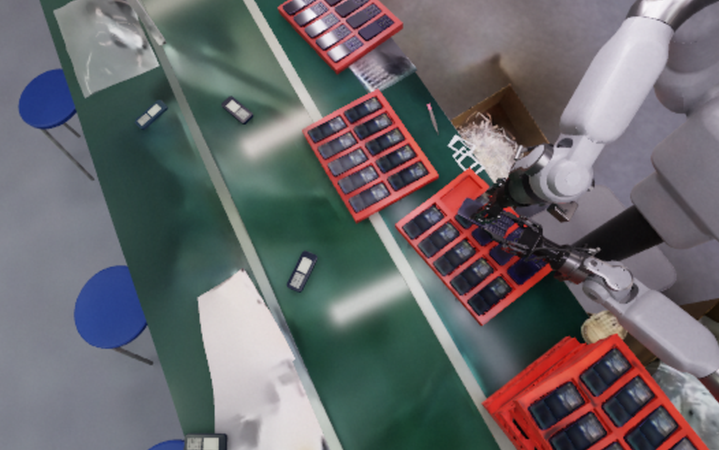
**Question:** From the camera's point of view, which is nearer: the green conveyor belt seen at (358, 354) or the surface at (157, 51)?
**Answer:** The green conveyor belt seen at (358, 354)

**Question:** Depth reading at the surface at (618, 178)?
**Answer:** 6.6 ft

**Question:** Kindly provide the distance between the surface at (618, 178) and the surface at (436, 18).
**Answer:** 4.3 ft

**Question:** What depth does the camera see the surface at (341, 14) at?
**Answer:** 4.9 ft

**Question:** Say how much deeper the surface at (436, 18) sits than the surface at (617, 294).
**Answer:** 4.8 ft

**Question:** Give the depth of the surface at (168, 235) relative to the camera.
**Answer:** 4.3 ft

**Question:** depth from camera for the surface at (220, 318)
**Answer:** 3.9 ft

